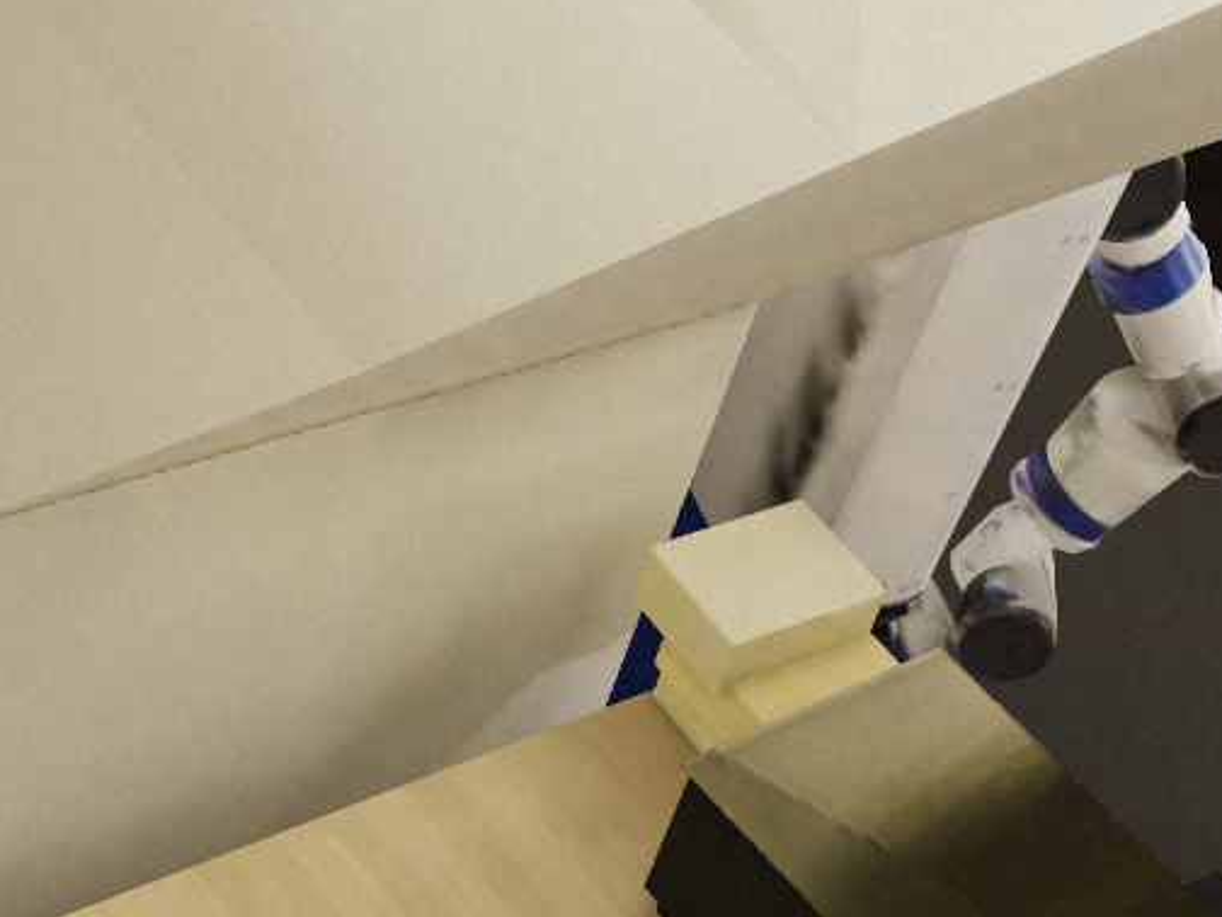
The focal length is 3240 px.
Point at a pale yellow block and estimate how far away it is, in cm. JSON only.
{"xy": [709, 605], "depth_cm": 247.6}
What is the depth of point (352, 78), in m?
1.530
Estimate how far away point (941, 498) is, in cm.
283.5
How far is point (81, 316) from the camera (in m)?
1.877
